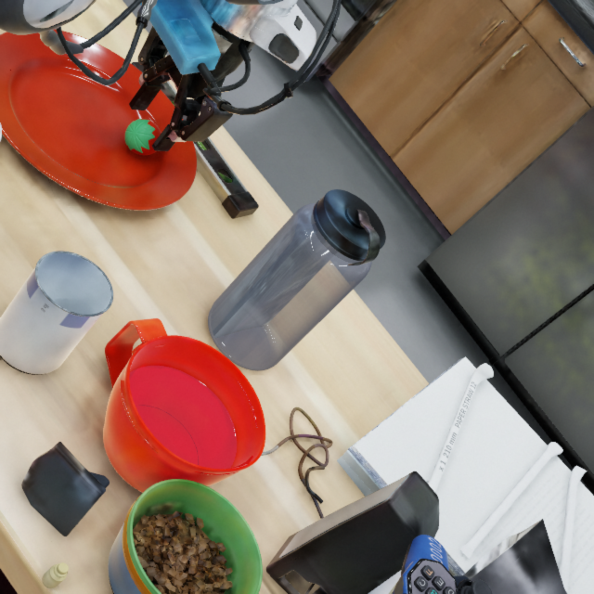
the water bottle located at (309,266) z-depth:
102.5 cm
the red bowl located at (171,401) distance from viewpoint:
97.9 cm
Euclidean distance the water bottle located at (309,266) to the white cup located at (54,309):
24.8 cm
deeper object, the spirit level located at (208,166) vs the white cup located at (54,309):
the spirit level
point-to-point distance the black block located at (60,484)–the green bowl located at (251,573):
17.2 cm
